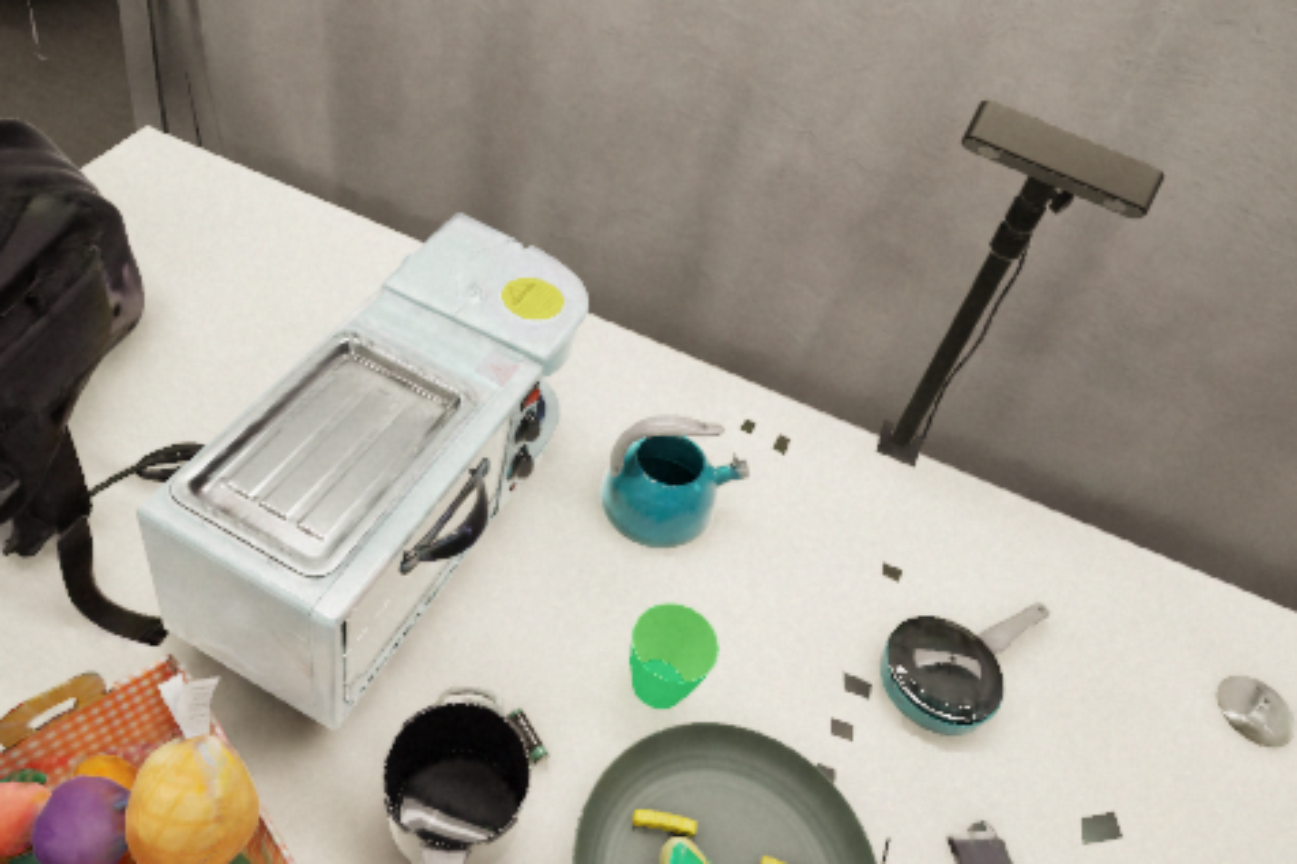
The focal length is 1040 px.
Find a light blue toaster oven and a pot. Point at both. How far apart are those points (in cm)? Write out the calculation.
Light blue toaster oven: pixel (238, 611), depth: about 80.3 cm
Pot: pixel (440, 813), depth: about 85.7 cm
Gap in the image plane: about 23.2 cm
Depth gap = 85.7 - 80.3 = 5.4 cm
Total distance = sqrt(gap in the image plane^2 + depth gap^2) = sqrt(23.2^2 + 5.4^2) = 23.8 cm
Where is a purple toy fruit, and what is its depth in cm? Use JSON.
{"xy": [66, 846], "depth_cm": 69.6}
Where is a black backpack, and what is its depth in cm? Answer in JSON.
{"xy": [23, 276], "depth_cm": 98.0}
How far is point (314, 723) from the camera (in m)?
0.896
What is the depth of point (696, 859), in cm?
81.1
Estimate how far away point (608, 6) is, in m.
1.422
